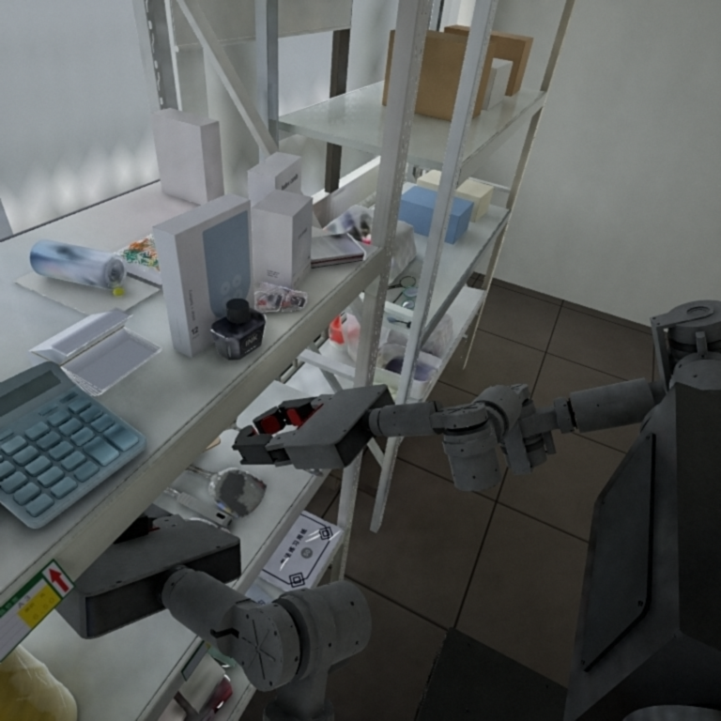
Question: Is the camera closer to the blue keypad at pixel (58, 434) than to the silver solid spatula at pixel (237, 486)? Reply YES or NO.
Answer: YES

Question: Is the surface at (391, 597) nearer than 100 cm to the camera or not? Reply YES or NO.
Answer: NO

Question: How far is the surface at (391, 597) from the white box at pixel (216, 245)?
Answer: roughly 156.5 cm

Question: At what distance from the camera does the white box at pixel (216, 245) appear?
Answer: Looks like 56.4 cm.

